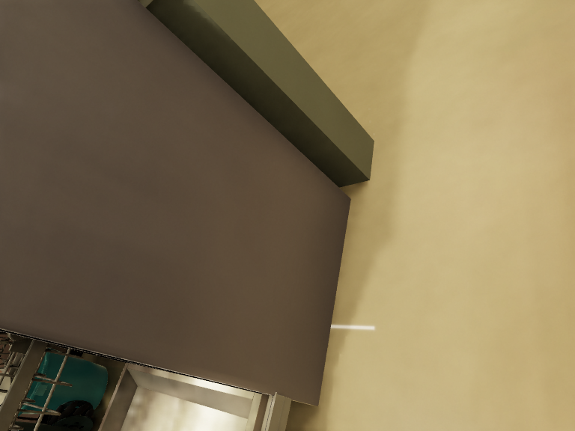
- dist the spot at (251, 408) to the spot at (297, 417)?
1) 17 cm 2) 11 cm
- 1
- between the spot at (72, 373) and the spot at (174, 52) which is further from camera
1) the spot at (174, 52) 2) the spot at (72, 373)
- 2
- What's the distance to the spot at (507, 422) from the camera position?
1) 97 cm 2) 24 cm 3) 61 cm 4) 38 cm
- 3
- depth from camera for the spot at (251, 408)
1) 157 cm 2) 73 cm
- 2
- How far is the spot at (297, 417) from me, looking through this camera?
1) 46 cm 2) 85 cm
- 2
